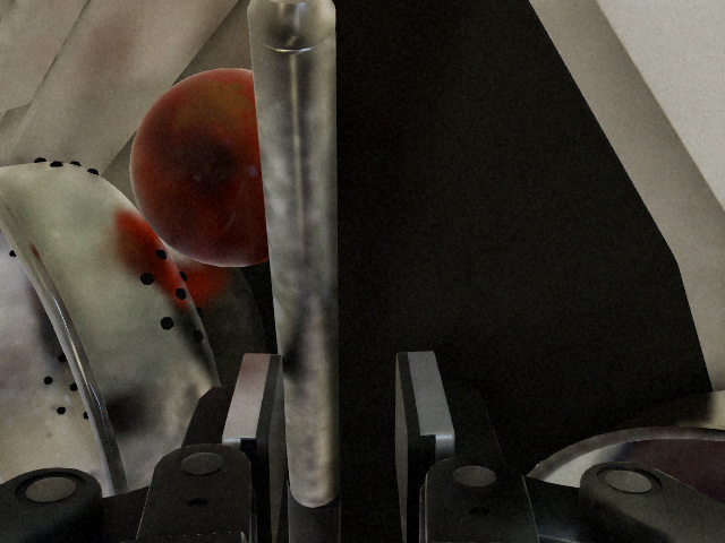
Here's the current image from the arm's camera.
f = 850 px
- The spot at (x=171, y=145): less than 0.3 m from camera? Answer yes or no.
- yes
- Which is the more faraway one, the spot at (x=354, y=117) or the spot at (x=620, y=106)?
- Looking at the spot at (x=354, y=117) and the spot at (x=620, y=106), the one further back is the spot at (x=354, y=117).
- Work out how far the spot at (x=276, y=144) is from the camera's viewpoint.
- The spot at (x=276, y=144) sits 0.11 m from the camera.
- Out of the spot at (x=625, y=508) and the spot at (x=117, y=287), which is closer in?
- When the spot at (x=625, y=508) and the spot at (x=117, y=287) are compared by distance to the camera, the closer is the spot at (x=625, y=508).
